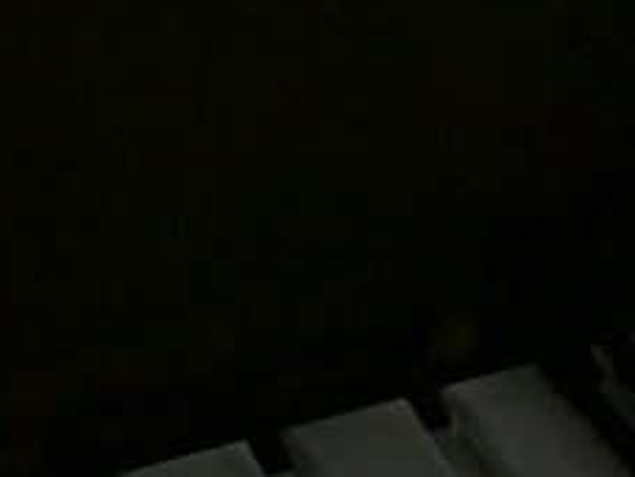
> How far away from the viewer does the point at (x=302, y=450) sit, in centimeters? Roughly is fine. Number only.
46
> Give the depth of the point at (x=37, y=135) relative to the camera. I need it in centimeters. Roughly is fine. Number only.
44
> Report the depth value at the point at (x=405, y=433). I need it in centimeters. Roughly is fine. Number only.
46
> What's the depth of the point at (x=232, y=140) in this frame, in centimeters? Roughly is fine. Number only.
45
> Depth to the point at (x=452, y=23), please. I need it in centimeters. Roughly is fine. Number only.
46
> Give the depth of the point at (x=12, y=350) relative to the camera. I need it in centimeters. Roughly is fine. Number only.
46
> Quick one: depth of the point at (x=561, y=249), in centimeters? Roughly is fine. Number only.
50
